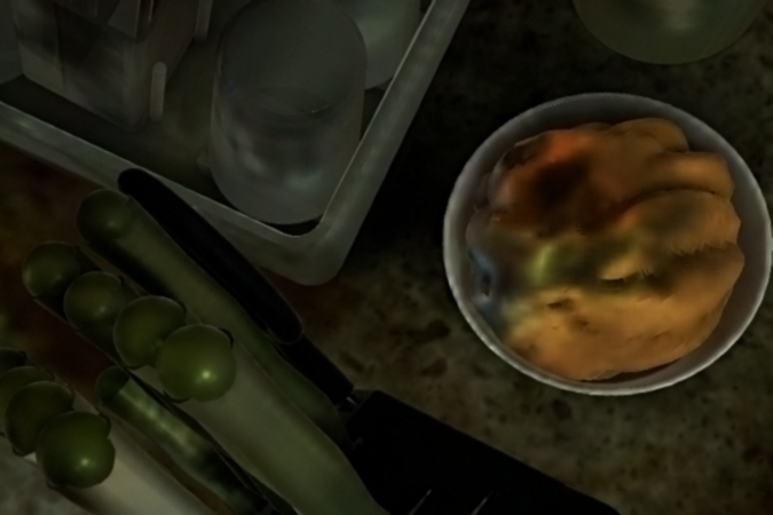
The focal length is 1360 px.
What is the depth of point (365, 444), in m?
0.474
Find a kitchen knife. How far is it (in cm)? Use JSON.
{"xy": [296, 445], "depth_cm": 34.3}
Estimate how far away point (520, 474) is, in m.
0.417
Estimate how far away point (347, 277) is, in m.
0.668
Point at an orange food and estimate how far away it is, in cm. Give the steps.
Pixel: (649, 267)
Endpoints: (470, 263), (736, 237)
Size in pixels = sqrt((736 - 470)**2 + (263 - 237)**2) = 267 px
Physical size ~ 11.2 cm
Distance from the camera = focal length * physical size / size in pixels = 1360 * 11.2 / 267 = 57.0 cm
